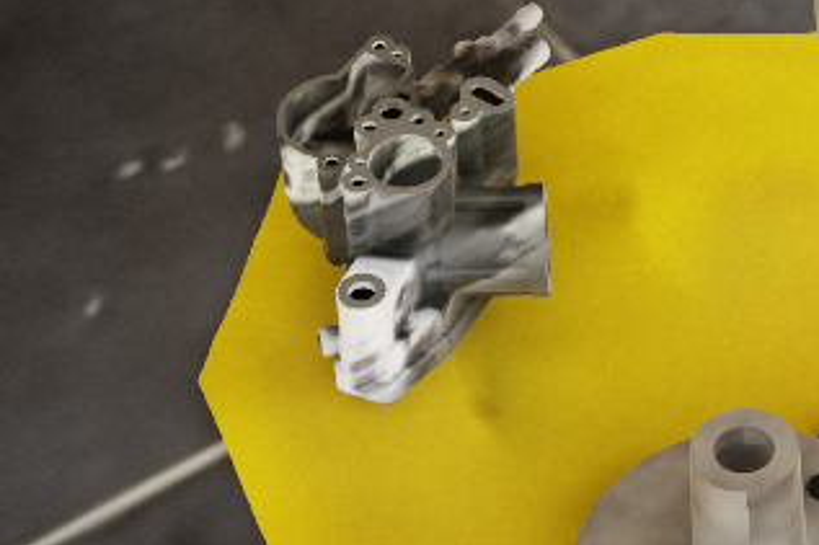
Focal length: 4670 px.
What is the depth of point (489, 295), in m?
1.48
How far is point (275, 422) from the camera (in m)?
1.46
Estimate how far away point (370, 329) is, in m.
1.44
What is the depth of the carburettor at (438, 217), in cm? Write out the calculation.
True size ≈ 9.9 cm
Edges: (401, 44), (464, 338)
Size in the image = √((464 - 401)² + (338 - 44)²) = 301 px
Distance = focal length · true size / size in the image = 4670 · 9.9 / 301 = 153.6 cm
